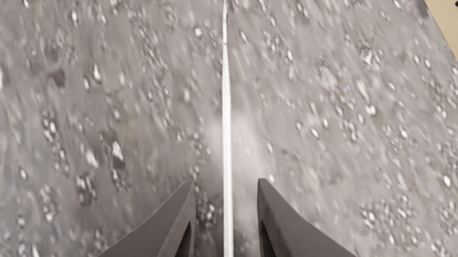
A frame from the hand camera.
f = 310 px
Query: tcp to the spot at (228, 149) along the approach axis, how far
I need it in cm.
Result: 2.6 cm
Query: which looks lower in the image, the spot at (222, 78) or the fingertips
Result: the fingertips
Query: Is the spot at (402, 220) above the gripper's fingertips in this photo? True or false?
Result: false
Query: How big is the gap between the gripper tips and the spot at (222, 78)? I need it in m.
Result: 0.056 m
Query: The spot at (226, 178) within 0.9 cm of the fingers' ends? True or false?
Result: false
